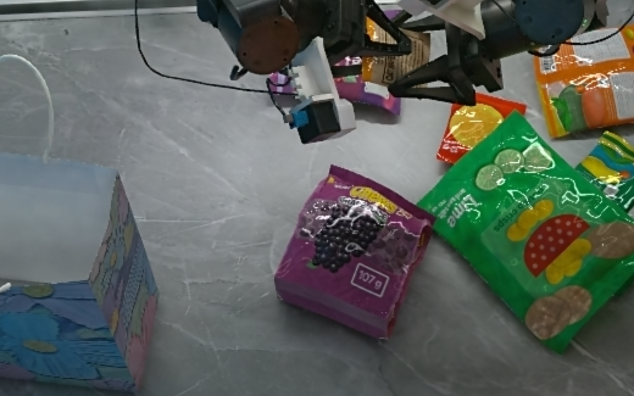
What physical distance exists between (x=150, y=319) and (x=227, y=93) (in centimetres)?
30.8

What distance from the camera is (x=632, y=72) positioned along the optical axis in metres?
1.441

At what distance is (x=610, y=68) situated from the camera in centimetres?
144.6

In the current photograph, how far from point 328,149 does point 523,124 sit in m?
0.223

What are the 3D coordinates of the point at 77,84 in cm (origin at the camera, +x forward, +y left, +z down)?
(150.9, 29.3, -13.8)

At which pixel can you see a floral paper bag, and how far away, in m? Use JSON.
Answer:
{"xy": [22, 261], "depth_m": 1.335}

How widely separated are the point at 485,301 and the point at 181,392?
335mm

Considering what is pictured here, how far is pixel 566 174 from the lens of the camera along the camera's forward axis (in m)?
1.342

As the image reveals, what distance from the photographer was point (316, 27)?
1152 millimetres

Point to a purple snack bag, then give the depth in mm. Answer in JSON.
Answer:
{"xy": [377, 243], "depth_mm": 1317}

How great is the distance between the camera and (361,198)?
1.345 m

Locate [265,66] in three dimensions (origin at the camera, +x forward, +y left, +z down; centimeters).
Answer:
(107.3, 4.5, -11.3)

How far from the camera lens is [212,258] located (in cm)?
138.6

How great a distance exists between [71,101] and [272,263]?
0.333 meters

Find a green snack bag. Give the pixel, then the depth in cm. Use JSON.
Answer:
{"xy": [513, 234], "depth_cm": 133.3}

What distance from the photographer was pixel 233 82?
4.921 feet

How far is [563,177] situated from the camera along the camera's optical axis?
1340mm
